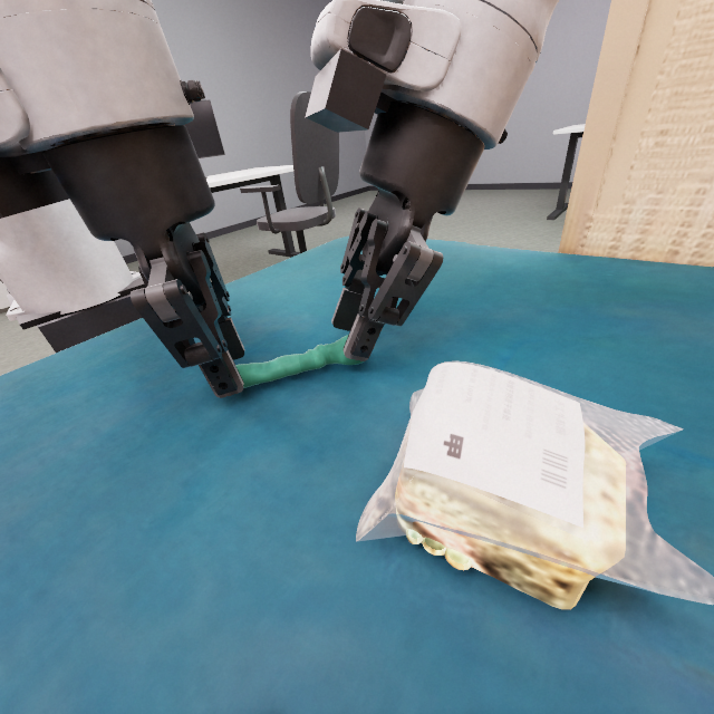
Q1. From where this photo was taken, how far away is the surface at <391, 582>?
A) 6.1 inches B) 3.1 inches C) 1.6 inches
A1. A

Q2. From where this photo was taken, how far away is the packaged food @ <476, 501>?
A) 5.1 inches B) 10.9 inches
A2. A

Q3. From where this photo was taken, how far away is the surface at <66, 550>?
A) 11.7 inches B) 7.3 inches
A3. B

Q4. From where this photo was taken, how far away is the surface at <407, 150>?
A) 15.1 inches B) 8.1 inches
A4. B

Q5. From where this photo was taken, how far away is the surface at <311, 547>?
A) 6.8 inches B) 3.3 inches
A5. A

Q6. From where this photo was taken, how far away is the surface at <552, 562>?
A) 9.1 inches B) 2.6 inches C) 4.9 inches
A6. C

